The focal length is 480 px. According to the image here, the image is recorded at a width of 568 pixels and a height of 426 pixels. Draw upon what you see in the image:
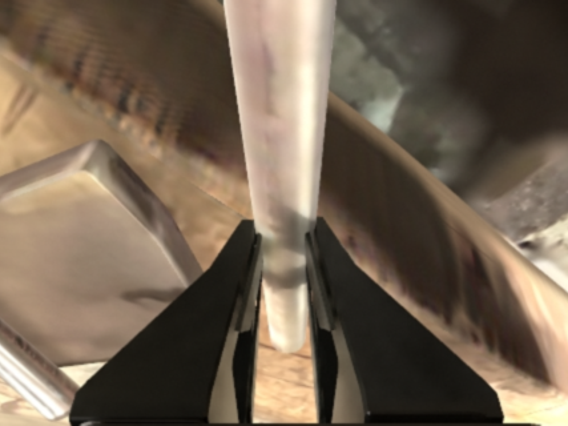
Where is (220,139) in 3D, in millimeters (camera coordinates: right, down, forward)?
(-30, -35, 228)

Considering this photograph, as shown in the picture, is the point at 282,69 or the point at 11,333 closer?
the point at 282,69

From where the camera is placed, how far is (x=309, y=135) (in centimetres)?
10.5

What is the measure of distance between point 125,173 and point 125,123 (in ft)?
0.067

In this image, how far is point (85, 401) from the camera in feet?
0.235

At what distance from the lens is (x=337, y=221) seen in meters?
0.256

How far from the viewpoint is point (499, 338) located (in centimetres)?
30.3

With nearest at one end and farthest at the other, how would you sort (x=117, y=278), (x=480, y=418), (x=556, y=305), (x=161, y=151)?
(x=480, y=418) → (x=161, y=151) → (x=117, y=278) → (x=556, y=305)

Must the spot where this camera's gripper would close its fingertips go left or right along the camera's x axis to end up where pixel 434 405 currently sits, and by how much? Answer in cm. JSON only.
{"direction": "right", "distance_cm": 2.2}

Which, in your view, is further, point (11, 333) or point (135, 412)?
point (11, 333)

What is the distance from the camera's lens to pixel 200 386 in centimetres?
7.3

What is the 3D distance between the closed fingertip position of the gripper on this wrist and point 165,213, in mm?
85

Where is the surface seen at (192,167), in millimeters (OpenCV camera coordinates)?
(-39, -20, 205)

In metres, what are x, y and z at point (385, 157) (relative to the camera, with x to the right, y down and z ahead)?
(0.071, -0.039, 0.340)

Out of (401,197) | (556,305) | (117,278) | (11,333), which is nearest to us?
(117,278)

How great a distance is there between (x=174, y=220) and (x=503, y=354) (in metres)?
0.215

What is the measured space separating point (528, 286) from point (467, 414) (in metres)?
0.378

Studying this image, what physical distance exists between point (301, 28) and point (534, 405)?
34.4 centimetres

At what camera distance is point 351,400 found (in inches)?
3.18

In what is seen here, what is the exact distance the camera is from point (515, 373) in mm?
301

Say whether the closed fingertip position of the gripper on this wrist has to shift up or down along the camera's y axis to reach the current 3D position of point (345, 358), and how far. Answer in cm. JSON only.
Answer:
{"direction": "down", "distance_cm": 1.8}

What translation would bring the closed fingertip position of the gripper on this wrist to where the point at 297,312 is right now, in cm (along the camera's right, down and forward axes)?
(0.4, 2.4, 1.0)

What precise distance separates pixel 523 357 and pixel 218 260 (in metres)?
0.273

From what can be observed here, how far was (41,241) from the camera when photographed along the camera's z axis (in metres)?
0.204

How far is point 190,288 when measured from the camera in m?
0.102

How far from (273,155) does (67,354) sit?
22.0 cm

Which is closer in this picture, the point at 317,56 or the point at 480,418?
the point at 480,418
